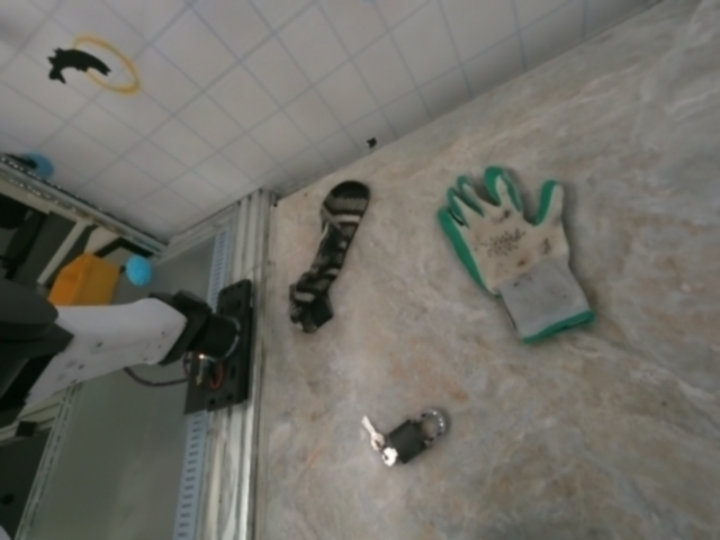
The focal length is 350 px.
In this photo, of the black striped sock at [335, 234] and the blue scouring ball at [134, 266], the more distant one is the blue scouring ball.
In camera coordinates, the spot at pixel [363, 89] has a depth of 21.7 inches.
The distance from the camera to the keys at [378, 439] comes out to 14.8 inches.
